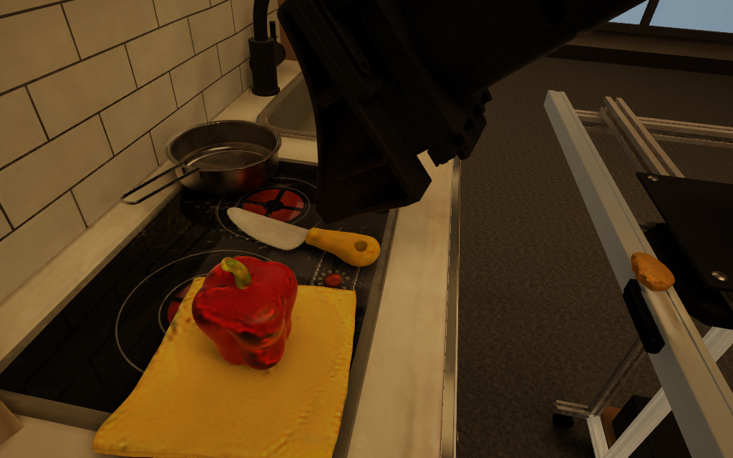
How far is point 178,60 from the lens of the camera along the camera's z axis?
415 mm

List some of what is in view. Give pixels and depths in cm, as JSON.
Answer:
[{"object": "knife", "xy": [365, 255], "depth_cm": 29.8}, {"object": "red bell pepper", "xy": [230, 306], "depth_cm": 19.7}, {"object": "silver pot", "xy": [234, 154], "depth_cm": 42.3}]

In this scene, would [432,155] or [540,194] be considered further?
[540,194]

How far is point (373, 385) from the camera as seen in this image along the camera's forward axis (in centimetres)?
23.7

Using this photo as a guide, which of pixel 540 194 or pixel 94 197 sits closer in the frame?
pixel 94 197

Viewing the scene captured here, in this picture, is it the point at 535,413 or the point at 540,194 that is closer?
the point at 535,413

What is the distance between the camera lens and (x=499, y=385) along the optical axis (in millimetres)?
1009

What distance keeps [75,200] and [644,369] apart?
4.038ft

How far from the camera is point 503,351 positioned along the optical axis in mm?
1085

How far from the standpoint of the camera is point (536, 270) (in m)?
1.334

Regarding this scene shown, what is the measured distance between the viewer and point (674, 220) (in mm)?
316

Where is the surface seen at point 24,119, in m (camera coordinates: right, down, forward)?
(-0.213, -0.068, 0.267)

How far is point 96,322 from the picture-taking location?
256 millimetres

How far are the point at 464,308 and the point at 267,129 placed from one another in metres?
0.923

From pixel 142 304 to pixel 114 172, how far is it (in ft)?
0.466

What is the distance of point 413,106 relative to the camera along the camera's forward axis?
0.188 meters

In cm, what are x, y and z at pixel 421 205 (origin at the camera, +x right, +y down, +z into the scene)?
(4.8, -2.1, 37.8)

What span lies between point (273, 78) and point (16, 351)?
41.7cm
